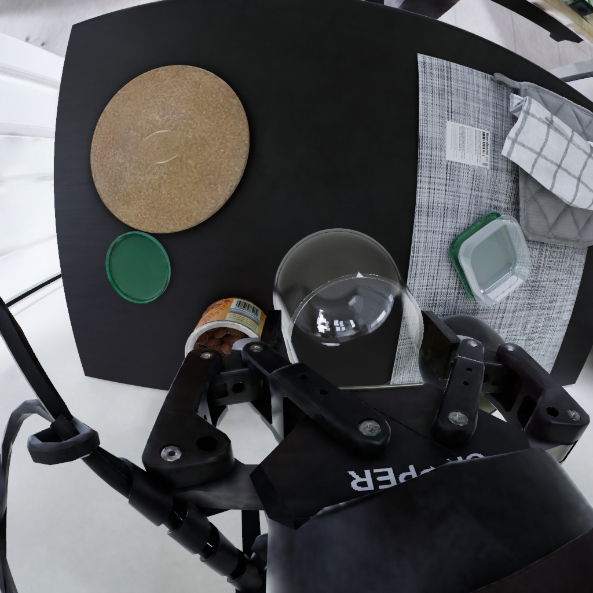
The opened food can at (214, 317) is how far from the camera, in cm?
28.5

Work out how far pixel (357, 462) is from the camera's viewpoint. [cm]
6.6

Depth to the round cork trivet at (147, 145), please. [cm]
25.9

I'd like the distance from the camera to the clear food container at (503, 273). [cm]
31.7

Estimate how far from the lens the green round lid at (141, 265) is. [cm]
31.4

